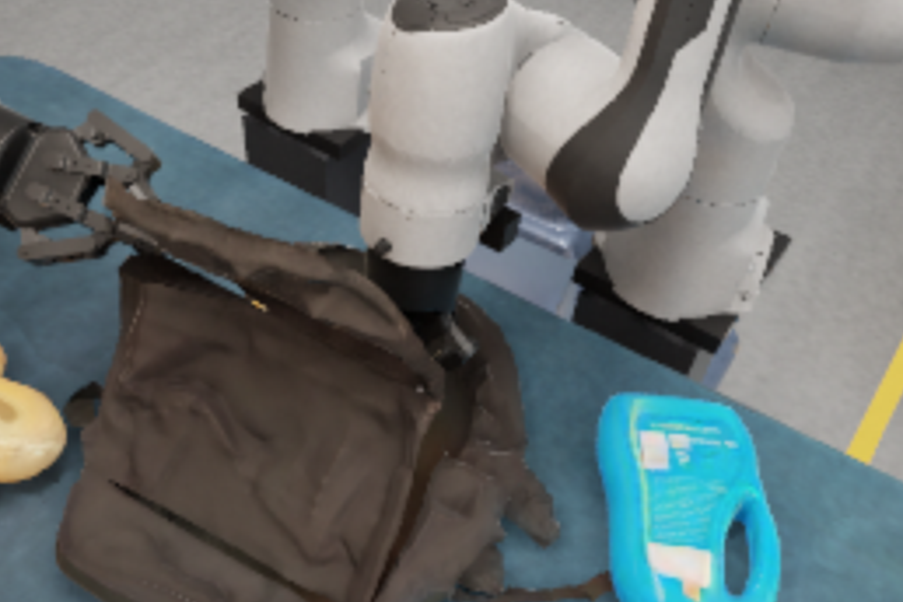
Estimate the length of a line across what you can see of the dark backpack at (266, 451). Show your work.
True size ≈ 45.9 cm
Edge pixels: (71, 395), (559, 536)
Apparent size = sqrt((559 - 71)^2 + (536 - 395)^2) = 508 px
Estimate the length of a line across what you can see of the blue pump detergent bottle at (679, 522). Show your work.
True size ≈ 13.6 cm
Edge pixels: (609, 530), (769, 512)
Apparent size = sqrt((769 - 609)^2 + (530 - 512)^2) = 161 px
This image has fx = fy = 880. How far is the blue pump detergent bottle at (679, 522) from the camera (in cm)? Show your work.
Depth = focal length * true size / apparent size = 880 * 13.6 / 161 = 74.3 cm
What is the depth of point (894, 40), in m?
0.662
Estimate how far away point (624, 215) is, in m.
0.548
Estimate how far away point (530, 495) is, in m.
0.759
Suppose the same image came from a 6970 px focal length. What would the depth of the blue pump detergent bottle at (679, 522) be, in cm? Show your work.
Depth = focal length * true size / apparent size = 6970 * 13.6 / 161 = 588.8 cm
